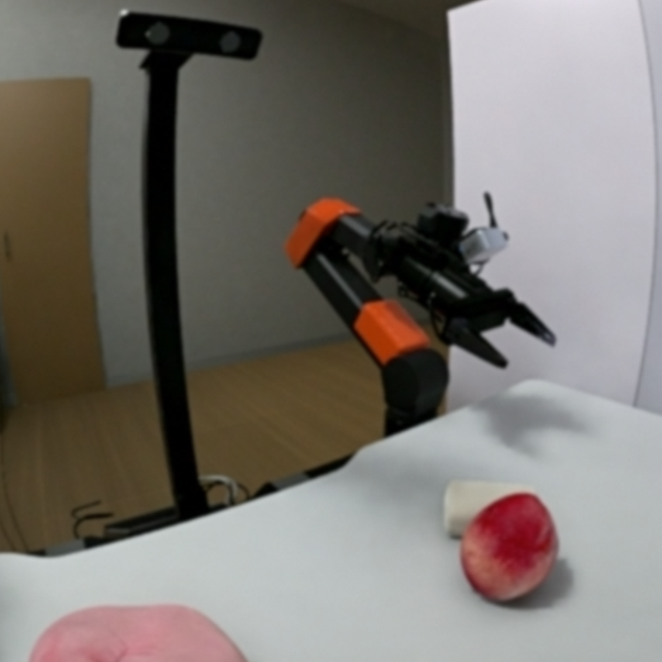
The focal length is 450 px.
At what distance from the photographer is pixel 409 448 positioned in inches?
20.32

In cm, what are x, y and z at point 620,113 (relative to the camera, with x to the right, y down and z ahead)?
(43.7, -33.3, 52.9)

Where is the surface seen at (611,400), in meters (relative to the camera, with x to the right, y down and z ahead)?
(0.452, 0.111, 0.620)

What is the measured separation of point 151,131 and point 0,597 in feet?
1.404

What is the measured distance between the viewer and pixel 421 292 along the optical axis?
0.557 metres

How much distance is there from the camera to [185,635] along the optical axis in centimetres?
17.9

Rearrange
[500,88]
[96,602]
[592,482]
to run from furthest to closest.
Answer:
[500,88] > [592,482] > [96,602]

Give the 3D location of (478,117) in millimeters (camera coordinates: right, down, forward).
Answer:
(274, -401, 748)

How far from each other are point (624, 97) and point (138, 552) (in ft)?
2.743

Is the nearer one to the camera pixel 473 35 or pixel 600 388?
pixel 600 388

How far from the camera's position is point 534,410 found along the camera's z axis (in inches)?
23.85

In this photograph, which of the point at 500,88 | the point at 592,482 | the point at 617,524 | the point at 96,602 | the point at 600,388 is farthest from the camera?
the point at 500,88

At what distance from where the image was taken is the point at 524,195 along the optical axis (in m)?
0.704

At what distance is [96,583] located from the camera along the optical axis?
28.2 centimetres

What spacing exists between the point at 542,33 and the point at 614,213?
1.116 feet

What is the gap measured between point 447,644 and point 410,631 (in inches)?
1.06

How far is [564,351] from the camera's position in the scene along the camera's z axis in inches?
27.06

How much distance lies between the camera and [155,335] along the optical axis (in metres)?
0.421

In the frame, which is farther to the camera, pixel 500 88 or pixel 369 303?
pixel 500 88

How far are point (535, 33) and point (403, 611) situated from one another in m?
0.846

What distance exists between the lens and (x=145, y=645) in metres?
0.162

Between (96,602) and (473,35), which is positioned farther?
(473,35)

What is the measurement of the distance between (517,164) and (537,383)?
38.4 cm
